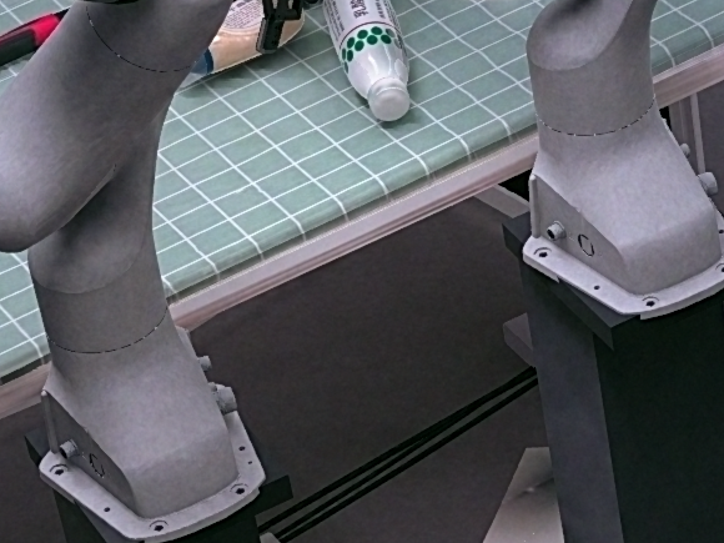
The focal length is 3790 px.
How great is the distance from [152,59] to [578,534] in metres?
0.953

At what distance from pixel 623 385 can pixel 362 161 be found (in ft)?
1.200

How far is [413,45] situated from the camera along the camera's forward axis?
3.885 metres

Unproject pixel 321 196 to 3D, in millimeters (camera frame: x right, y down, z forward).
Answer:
(-40, -73, 3697)

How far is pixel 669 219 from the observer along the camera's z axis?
11.266ft

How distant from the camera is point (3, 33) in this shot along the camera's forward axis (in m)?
4.028

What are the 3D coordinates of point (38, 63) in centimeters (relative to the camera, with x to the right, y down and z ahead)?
(-26.6, -17.1, 311.6)

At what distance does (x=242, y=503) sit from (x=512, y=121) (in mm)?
616

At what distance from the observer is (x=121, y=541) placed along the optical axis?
3.292 meters

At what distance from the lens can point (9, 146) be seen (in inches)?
122.72

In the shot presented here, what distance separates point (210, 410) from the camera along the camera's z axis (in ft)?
10.866

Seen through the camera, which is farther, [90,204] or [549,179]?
[549,179]

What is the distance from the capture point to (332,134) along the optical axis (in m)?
3.781

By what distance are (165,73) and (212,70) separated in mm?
820

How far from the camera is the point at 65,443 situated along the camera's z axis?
10.993 feet

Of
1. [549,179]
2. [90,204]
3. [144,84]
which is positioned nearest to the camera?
[144,84]

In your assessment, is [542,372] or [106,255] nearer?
[106,255]

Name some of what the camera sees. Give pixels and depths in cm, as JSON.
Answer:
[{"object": "white bottle", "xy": [362, 18], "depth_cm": 381.9}]
